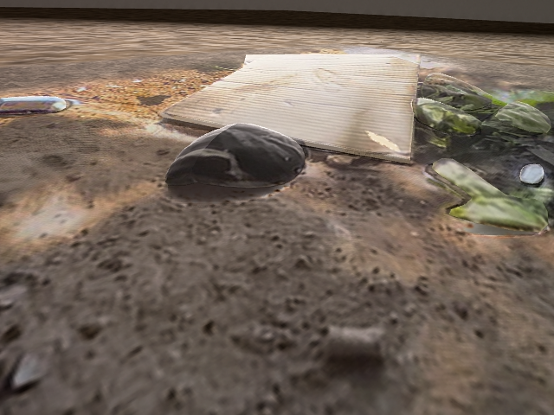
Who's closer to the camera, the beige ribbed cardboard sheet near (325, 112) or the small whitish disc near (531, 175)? small whitish disc
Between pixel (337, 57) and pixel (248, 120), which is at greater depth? pixel (337, 57)
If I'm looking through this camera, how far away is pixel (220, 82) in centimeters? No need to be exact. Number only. 63
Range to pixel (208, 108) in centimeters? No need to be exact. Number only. 47
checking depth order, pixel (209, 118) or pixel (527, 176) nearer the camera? pixel (527, 176)
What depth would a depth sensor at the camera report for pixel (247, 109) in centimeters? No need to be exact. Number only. 47
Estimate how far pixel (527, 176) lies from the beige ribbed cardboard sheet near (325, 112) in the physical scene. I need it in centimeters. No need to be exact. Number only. 23
